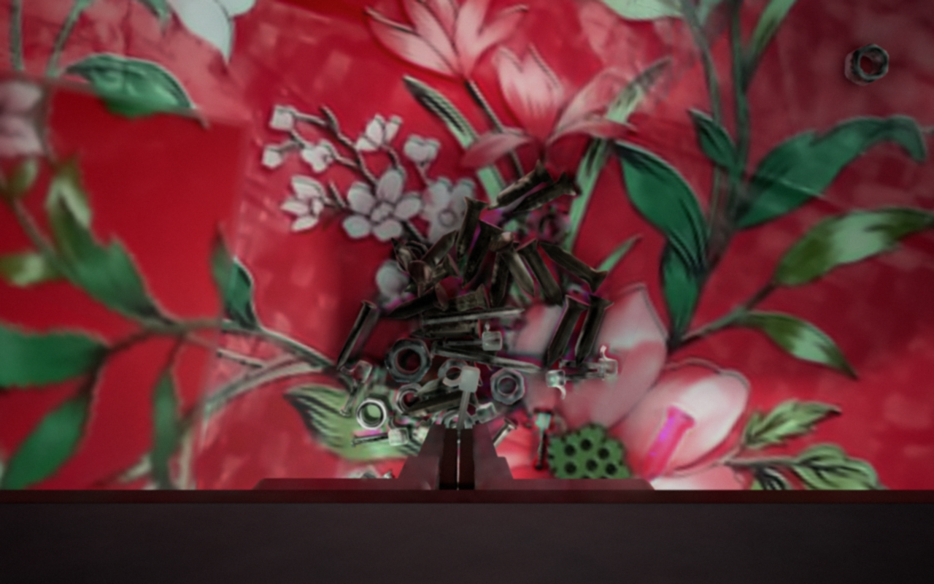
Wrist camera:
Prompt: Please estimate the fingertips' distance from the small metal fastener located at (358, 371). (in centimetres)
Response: Around 5 centimetres

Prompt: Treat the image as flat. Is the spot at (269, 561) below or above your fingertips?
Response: Below

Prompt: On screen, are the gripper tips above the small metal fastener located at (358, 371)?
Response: No

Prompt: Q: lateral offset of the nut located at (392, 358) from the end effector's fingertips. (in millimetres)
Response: Left: 20 millimetres

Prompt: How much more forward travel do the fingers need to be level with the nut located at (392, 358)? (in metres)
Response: Around 0.04 metres

